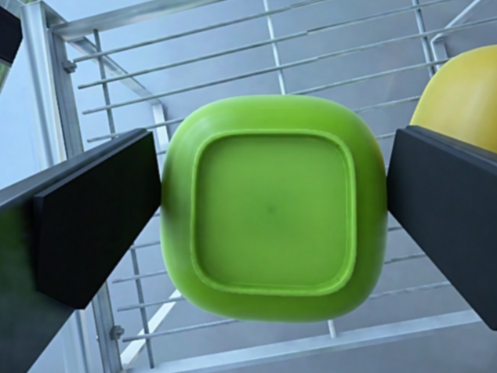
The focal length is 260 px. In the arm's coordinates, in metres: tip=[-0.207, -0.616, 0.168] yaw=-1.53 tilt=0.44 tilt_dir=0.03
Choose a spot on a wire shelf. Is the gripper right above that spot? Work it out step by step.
Wire shelf: at (44, 72)
Where the gripper would land: (264, 179)
Offset right in the picture ≈ -0.114 m
Offset up in the picture ≈ 0.051 m
Picture right, in the arm's axes = (cos(yaw), sin(yaw)) = (cos(-1.53), sin(-1.53)) = (0.041, -0.999)
Picture up, in the arm's axes = (-sin(yaw), cos(yaw)) = (0.999, 0.041)
Move = offset right × picture right + offset up × picture up = -0.114 × (0.041, -0.999) + 0.051 × (0.999, 0.041) = (0.046, 0.116) m
New position = tip + move = (-0.207, -0.616) + (0.046, 0.116) = (-0.161, -0.500) m
Distance to move = √(0.046² + 0.116²) = 0.125 m
Lined up (within 0.02 m)? 0.125 ≥ 0.02, so no
